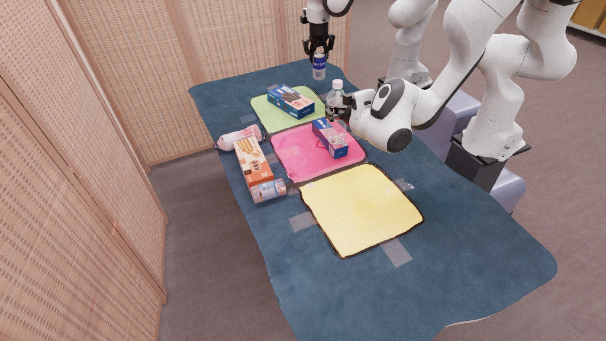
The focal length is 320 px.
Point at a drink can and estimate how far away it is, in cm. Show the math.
Pixel: (316, 67)
Edge pixels: (318, 52), (318, 80)
Size in pixels = 80 - 52 = 28 px
Real size ≈ 11.5 cm
Distance from the camera = focal length · real size / size in pixels = 320 · 11.5 / 28 = 131.4 cm
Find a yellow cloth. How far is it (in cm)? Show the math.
Pixel: (354, 206)
Edge pixels: (303, 202), (424, 222)
Size in pixels = √((424 - 303)² + (222 - 202)²) = 123 px
Real size ≈ 36.4 cm
Distance from the camera = focal length · real size / size in pixels = 320 · 36.4 / 123 = 94.7 cm
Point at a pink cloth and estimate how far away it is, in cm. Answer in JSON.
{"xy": [293, 147], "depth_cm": 120.8}
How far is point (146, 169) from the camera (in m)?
2.18
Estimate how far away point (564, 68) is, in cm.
87.1
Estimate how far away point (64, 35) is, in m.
1.12
